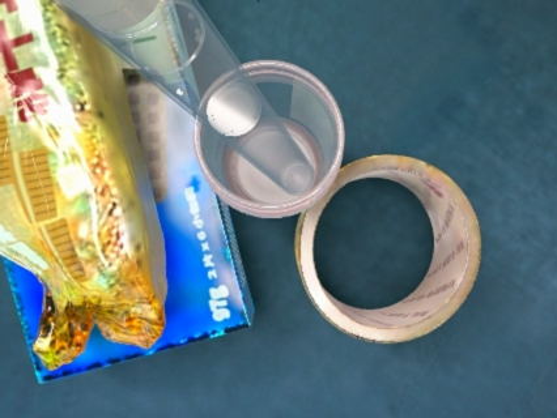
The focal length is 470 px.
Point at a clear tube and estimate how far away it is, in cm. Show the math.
Pixel: (224, 88)
Opposite edges: (175, 101), (224, 40)
Size in pixels = √((224 - 175)² + (101 - 40)²) = 78 px
Real size ≈ 2.0 cm
Depth = focal length · real size / size in pixels = 470 · 2.0 / 78 = 12.1 cm
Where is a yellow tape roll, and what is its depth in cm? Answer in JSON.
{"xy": [437, 286], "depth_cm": 25.4}
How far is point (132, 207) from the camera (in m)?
0.176
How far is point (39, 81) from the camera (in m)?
0.163
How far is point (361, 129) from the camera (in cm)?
28.0
